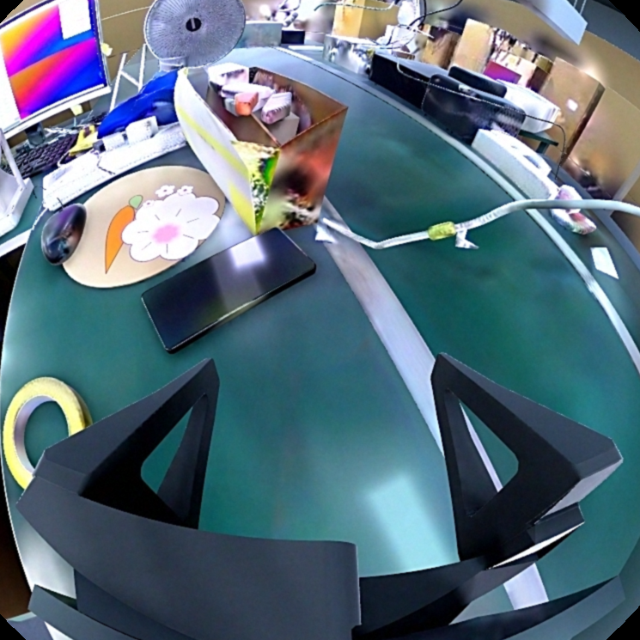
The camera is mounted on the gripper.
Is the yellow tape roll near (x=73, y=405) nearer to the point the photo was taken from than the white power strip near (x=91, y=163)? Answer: yes
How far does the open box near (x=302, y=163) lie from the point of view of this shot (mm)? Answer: 245 mm
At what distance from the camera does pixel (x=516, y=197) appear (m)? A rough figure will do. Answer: 0.46 m
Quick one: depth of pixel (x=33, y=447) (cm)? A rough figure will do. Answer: 16 cm
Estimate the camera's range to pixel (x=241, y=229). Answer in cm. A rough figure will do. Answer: 31 cm
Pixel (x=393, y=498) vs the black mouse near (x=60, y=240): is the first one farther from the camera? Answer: no
